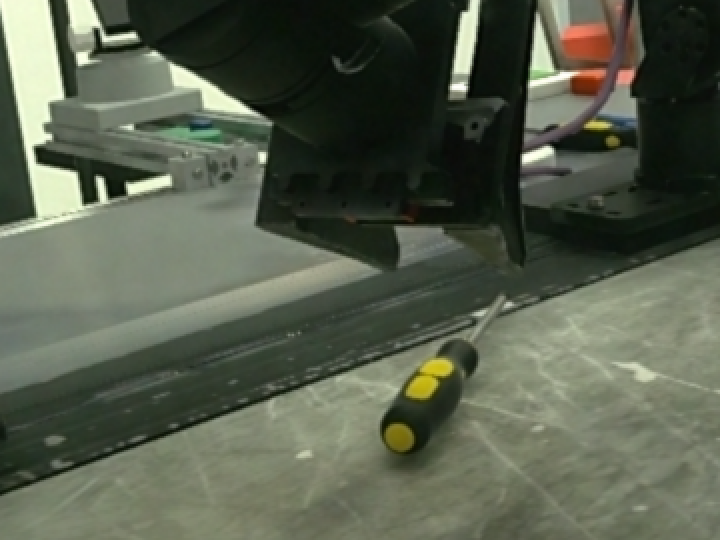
- measured depth of pixel (x=493, y=133): 53.2cm
- pixel (x=49, y=487) z-depth: 63.2cm
- range to pixel (x=701, y=103): 91.1cm
- pixel (x=257, y=57) range from camera: 46.6cm
